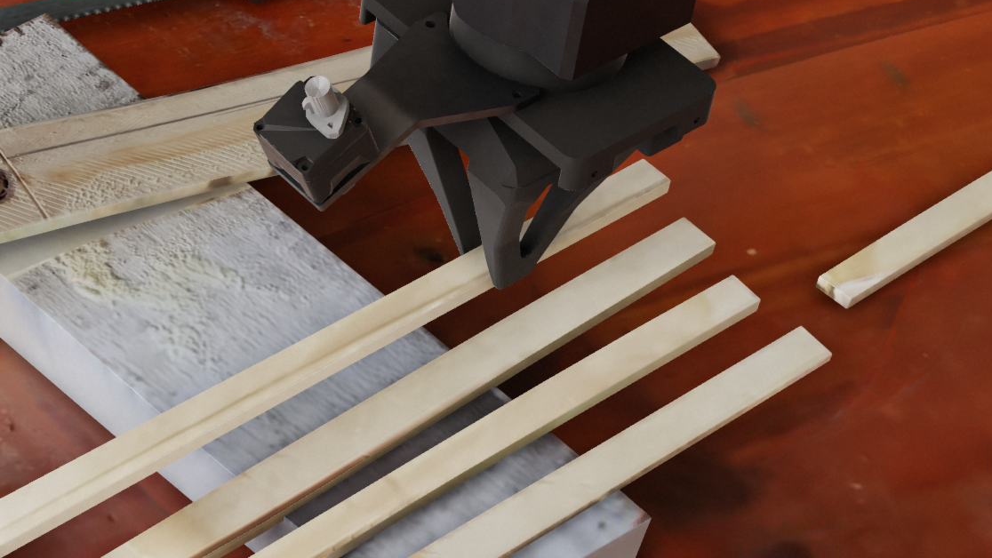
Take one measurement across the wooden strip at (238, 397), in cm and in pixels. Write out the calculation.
Physical size ≈ 1.5 cm
Edges: (228, 378), (251, 419)
Size in pixels = √((251 - 228)² + (419 - 378)²) = 47 px
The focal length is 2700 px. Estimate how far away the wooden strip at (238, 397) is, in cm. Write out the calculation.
Distance from the camera = focal length · physical size / size in pixels = 2700 · 1.5 / 47 = 86.2 cm
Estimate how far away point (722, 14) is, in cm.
110.9
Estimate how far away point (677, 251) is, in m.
0.96
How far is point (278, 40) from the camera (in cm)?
104.5
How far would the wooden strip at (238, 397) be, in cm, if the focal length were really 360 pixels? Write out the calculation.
Distance from the camera = focal length · physical size / size in pixels = 360 · 1.5 / 47 = 11.5 cm
